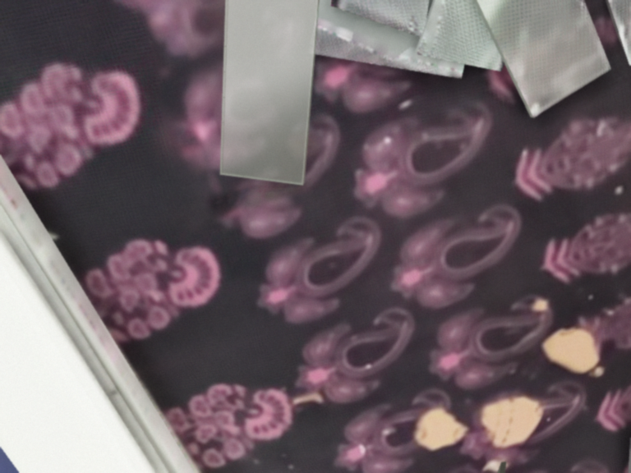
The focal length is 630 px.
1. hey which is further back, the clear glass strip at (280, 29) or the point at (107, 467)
point at (107, 467)
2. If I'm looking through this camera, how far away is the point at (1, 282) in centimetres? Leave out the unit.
19.4
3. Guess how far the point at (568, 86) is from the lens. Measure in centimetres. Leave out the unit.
18.6
